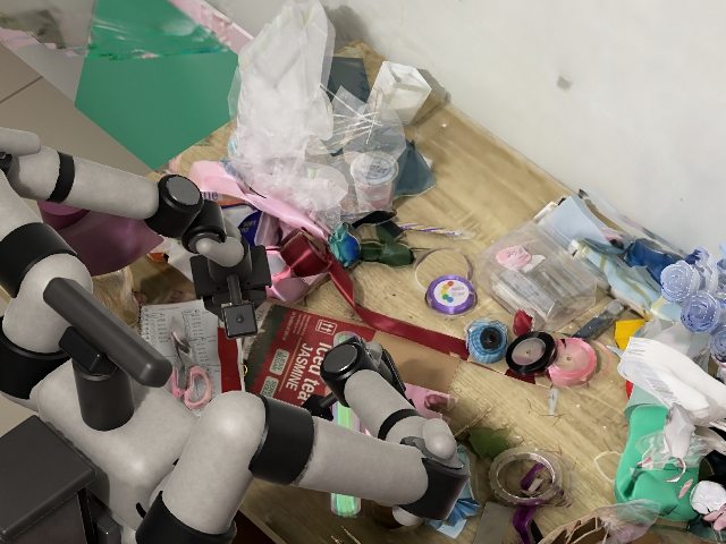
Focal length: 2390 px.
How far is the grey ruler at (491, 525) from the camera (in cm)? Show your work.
True size ≈ 3.6 cm
Opposite edges: (479, 521), (505, 530)
Size in the image = √((505 - 479)² + (530 - 521)²) = 28 px
Distance = focal length · true size / size in the image = 2390 · 3.6 / 28 = 307.3 cm
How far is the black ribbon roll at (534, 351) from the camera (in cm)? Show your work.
True size ≈ 7.1 cm
Opposite edges: (508, 365), (554, 342)
Size in the image = √((554 - 508)² + (365 - 342)²) = 51 px
Distance = focal length · true size / size in the image = 2390 · 7.1 / 51 = 332.7 cm
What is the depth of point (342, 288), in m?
3.37
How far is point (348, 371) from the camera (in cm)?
292.9
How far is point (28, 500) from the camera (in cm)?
256.8
